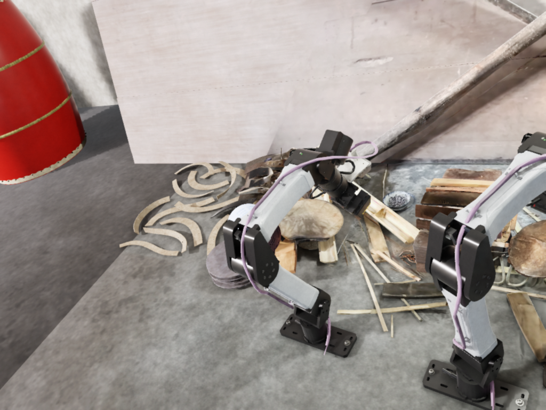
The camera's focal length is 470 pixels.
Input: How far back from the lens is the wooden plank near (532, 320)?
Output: ~3.5 ft
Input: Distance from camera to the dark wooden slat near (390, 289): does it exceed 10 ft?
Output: no
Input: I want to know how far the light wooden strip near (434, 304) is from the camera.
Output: ~3.9 ft
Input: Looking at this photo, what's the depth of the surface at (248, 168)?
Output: ~5.9 ft
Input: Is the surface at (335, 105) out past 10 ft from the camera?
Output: no
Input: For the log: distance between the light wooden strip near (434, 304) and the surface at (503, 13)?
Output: ~2.9 ft
